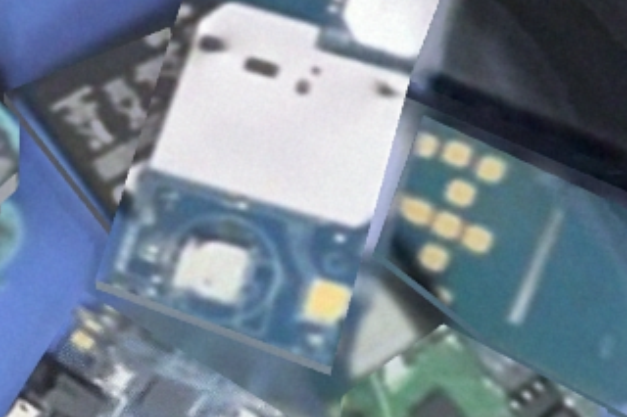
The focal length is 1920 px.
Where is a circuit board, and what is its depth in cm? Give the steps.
Location: (296, 6)
Edges: (170, 38), (401, 111)
Size in the image = sqrt((401 - 170)^2 + (111 - 38)^2) = 242 px
Actual size: about 4.3 cm
Depth = focal length * actual size / size in the image = 1920 * 4.3 / 242 = 34.1 cm
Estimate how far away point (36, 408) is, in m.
0.317
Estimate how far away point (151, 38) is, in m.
0.348
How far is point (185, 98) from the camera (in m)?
0.340
